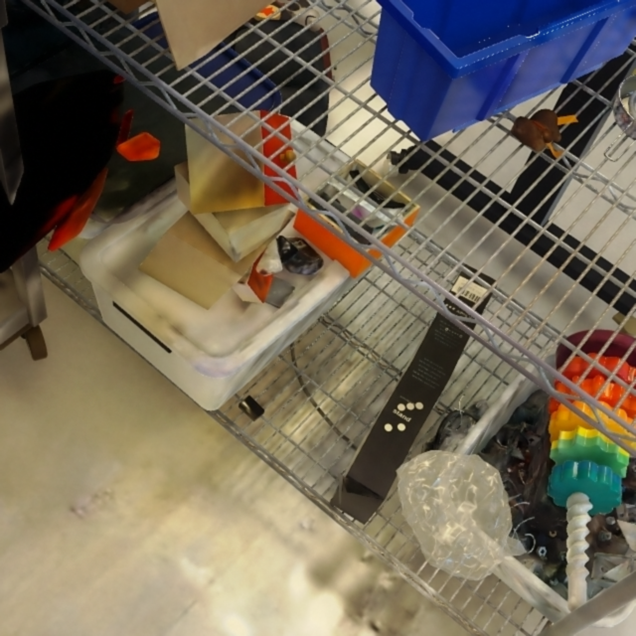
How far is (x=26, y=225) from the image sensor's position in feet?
4.088

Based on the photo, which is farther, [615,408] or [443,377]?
[443,377]

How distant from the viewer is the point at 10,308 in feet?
4.672

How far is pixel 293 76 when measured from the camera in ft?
3.283

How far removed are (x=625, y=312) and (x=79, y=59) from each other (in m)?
1.085

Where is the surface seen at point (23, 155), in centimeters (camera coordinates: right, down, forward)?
(-38.1, -21.0, 117.3)

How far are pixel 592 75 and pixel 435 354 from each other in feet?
1.611

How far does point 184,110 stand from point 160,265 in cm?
30.4

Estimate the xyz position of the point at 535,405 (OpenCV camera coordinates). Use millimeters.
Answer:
(356, 144, 1487)

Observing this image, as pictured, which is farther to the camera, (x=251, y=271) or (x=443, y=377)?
(x=443, y=377)

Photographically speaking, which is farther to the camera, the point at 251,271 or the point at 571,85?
the point at 571,85

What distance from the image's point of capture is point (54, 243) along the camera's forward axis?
4.165 feet

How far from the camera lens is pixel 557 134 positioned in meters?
1.001

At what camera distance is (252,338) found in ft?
4.285

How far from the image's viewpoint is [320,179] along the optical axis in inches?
58.72

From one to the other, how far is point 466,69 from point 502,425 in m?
0.739

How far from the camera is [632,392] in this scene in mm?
853
